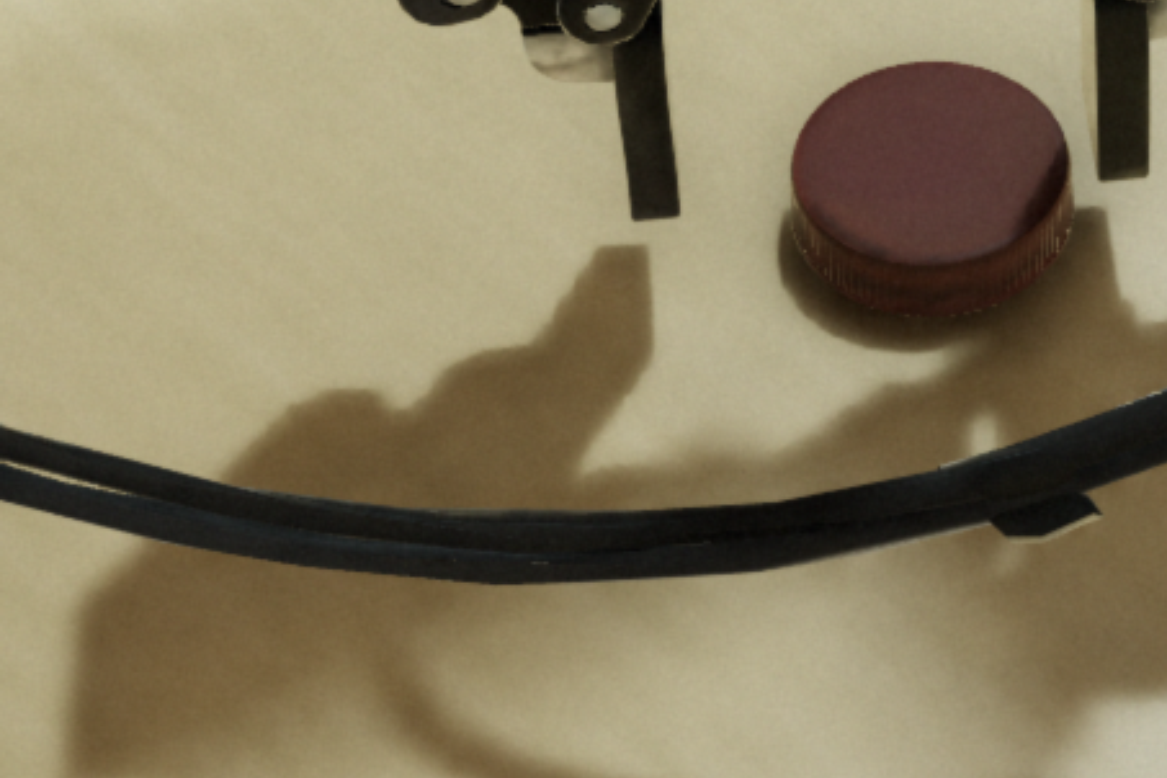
- How much distance separates the camera from the dark red bottle cap in mm?
- 594 millimetres.
- The dark red bottle cap less wide than 20 millimetres? True or false?
- False.
